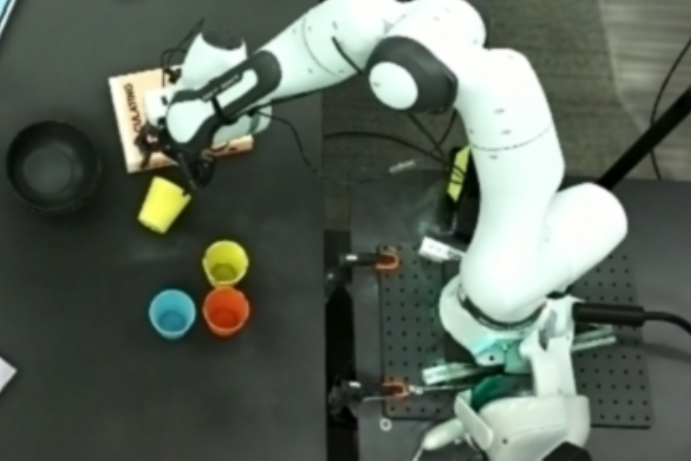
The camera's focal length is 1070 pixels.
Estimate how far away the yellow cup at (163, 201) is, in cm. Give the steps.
Real span ≈ 9.2 cm
Edge pixels: (147, 225), (175, 184)
Span in the image = √((175 - 147)² + (225 - 184)²) = 50 px
Depth = focal length · real span / span in the image = 1070 · 9.2 / 50 = 196.9 cm
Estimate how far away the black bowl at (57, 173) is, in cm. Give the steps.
Real span ≈ 17.0 cm
Edge pixels: (5, 165), (98, 165)
Span in the image = 98 - 5 = 93 px
Depth = focal length · real span / span in the image = 1070 · 17.0 / 93 = 195.6 cm
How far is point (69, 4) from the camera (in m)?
2.18
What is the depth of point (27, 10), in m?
2.17
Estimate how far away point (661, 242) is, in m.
1.91
